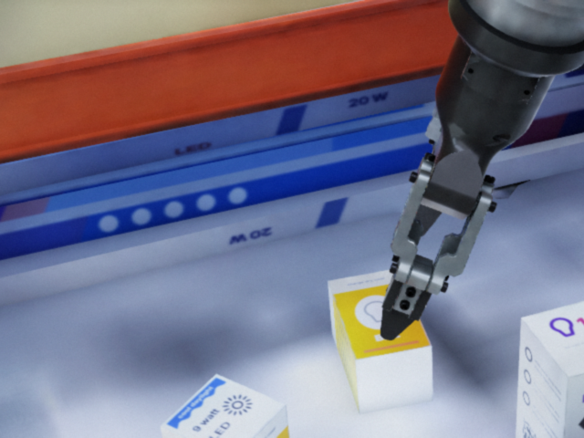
**Question:** depth from camera for the long tube light box at 274,220
Reply in plain English.
**Answer:** Depth: 107.5 cm.

**Question:** camera-to-point at 192,235 minus camera-to-point at 461,267? Reply in plain English.
**Answer:** Roughly 49.8 cm farther from the camera.

**Question:** What is the depth value of the point at 87,164? Reply in plain English.
**Answer:** The camera is 108.6 cm from the point at 87,164.

**Question:** Which lies at the greater depth: the point at 555,133 or the point at 572,429? Reply in plain English.
**Answer:** The farther one is the point at 555,133.

**Question:** how far apart the point at 572,429 and the long tube light box at 274,220
Reply in plain English.
**Answer:** About 39.6 cm, straight-line.

**Question:** From this vantage point, how far off is the point at 141,268? Reply in plain English.
**Answer:** 105.9 cm from the camera.

**Question:** How much distance separates the camera from the point at 273,198? Reply in plain English.
**Answer:** That's 108.9 cm.

